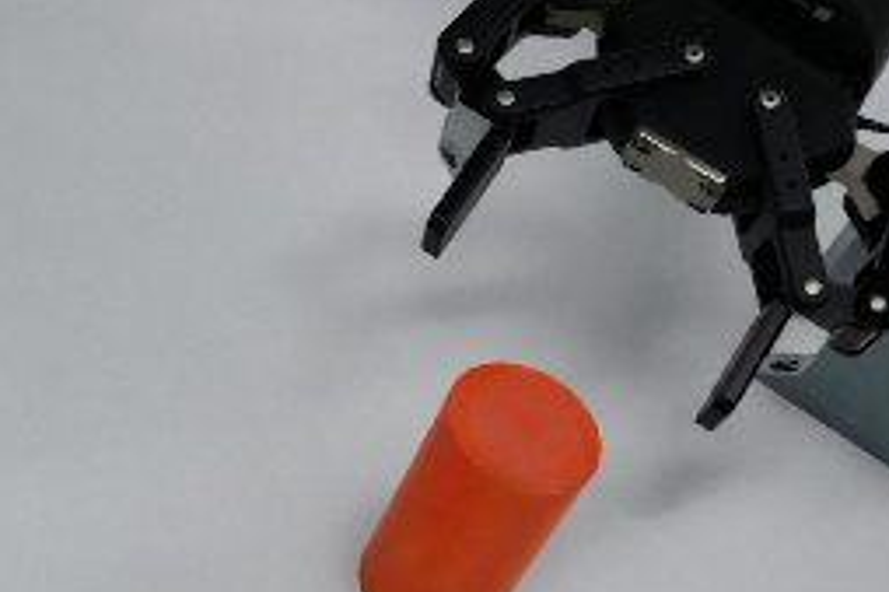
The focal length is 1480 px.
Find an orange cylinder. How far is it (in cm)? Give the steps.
Pixel: (449, 572)
Edges: (410, 462), (540, 549)
Size in pixels = sqrt((540 - 410)**2 + (549 - 462)**2) = 156 px
Physical size ~ 4.4 cm
Distance = focal length * physical size / size in pixels = 1480 * 4.4 / 156 = 41.7 cm
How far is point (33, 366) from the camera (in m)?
0.458
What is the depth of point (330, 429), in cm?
48.4
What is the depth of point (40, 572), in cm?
41.2
